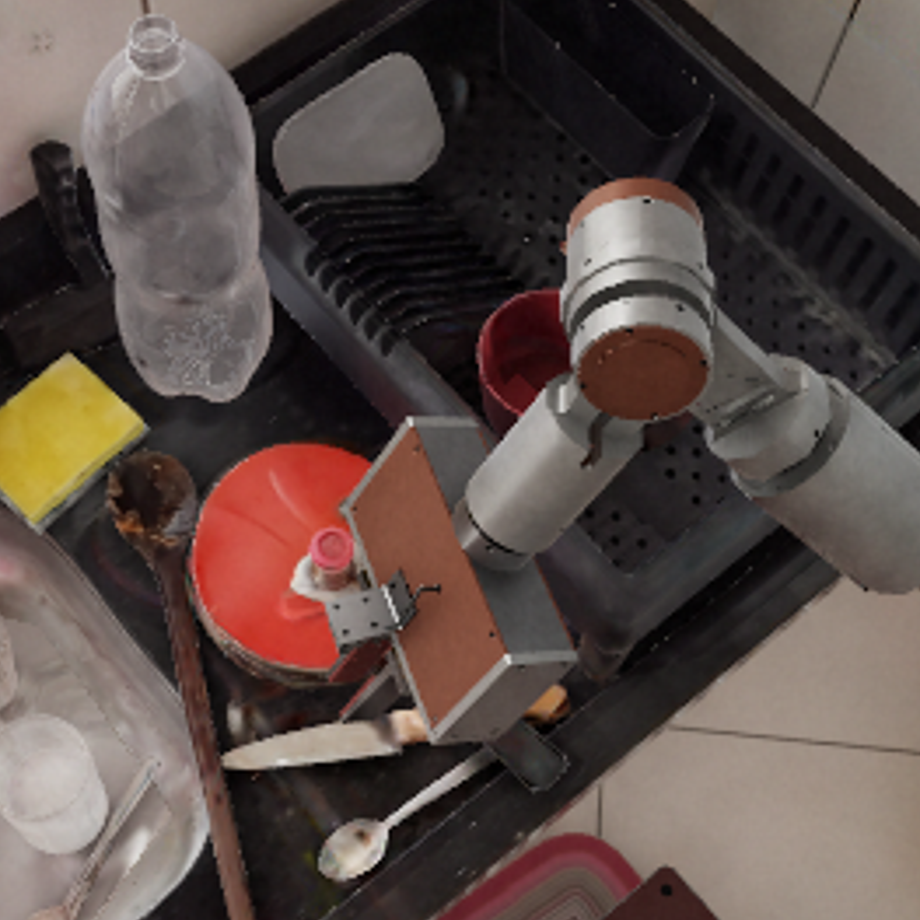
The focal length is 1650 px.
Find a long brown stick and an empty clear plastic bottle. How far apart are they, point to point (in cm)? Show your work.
Long brown stick: at (173, 512), depth ≈ 115.8 cm
Empty clear plastic bottle: at (197, 236), depth ≈ 98.0 cm
Offset across the image ≈ 17.0 cm
Depth offset = 115.8 - 98.0 = 17.8 cm
Straight-line distance = sqrt(offset across the image^2 + depth offset^2) = sqrt(17.0^2 + 17.8^2) = 24.6 cm
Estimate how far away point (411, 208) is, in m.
1.221
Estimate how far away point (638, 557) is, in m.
1.137
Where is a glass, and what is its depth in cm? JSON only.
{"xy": [43, 750], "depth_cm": 115.7}
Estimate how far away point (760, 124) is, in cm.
117.3
